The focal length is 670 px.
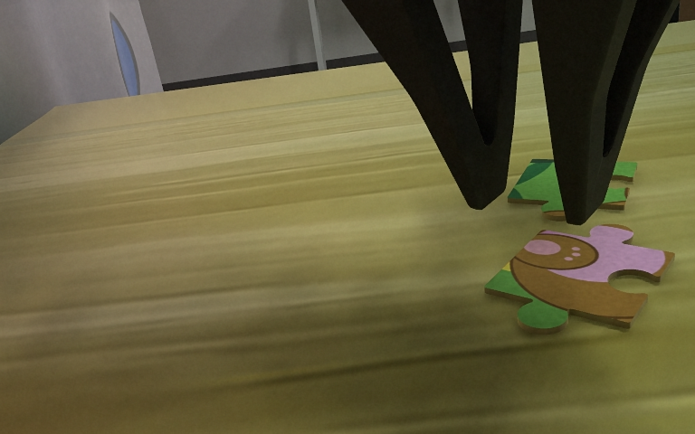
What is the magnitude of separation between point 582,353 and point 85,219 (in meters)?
0.221

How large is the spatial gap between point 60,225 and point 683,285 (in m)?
0.245

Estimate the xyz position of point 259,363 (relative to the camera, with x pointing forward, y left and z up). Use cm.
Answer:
(18.2, 2.4, -3.9)

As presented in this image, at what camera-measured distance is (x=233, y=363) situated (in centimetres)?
18.3

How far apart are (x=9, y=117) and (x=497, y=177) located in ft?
1.328

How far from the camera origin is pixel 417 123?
361 millimetres

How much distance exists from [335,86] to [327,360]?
0.315 metres

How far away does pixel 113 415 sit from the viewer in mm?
170

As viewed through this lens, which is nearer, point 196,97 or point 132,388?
point 132,388

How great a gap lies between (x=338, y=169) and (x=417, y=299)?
4.88 inches

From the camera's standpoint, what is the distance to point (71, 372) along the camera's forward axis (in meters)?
0.190

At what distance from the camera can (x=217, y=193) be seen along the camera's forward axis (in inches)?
11.98

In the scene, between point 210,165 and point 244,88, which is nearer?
point 210,165

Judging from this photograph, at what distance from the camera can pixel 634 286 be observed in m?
0.191

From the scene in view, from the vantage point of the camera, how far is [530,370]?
0.164 m

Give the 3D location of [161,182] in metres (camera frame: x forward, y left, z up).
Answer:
(0.330, 0.091, 0.017)

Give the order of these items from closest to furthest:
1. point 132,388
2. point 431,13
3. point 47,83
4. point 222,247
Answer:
point 431,13, point 132,388, point 222,247, point 47,83

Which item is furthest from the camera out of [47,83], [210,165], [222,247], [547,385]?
[47,83]

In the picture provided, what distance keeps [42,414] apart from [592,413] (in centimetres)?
13.6

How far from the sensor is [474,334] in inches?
7.08

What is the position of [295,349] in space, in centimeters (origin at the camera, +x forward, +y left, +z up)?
(18.5, 1.4, -3.6)

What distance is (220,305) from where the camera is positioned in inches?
8.38
